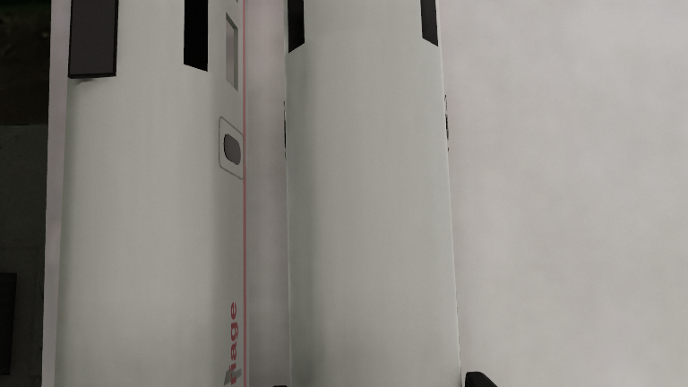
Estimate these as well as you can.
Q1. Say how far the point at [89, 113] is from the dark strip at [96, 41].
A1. ~1.4cm

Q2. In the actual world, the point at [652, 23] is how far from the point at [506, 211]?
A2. ~6.2cm

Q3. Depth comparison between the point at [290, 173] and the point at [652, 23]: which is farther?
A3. The point at [652, 23]

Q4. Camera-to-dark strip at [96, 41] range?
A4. ~11.1cm

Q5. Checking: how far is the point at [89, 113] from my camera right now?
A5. ~11.0cm

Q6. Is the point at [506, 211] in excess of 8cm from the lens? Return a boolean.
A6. True

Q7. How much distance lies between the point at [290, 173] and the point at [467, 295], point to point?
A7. ~5.8cm

